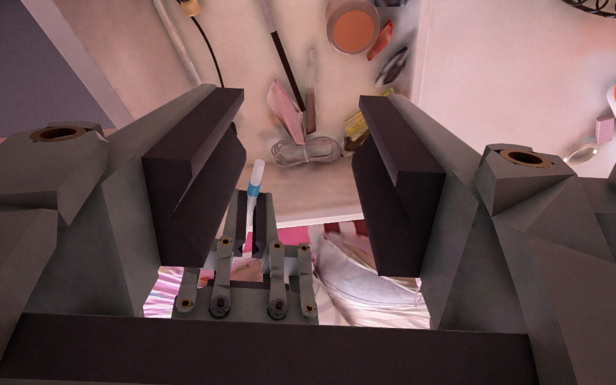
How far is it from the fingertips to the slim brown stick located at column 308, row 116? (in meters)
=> 0.28 m.
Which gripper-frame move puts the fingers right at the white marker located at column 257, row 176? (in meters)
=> 0.04 m to the left, then 0.08 m down, then 0.14 m forward.
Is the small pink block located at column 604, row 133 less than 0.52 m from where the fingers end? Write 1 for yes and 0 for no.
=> 1
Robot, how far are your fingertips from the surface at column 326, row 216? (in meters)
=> 0.28 m.
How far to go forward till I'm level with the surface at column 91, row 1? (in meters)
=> 0.14 m.
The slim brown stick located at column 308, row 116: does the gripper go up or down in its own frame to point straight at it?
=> Down.
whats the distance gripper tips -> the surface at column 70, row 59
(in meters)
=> 0.18 m.
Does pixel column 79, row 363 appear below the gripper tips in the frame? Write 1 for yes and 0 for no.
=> 1.
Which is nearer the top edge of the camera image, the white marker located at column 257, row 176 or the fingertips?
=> The fingertips.
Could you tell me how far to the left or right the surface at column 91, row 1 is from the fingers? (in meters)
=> 0.12 m to the left.
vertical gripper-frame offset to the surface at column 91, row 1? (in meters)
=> 0.03 m up.
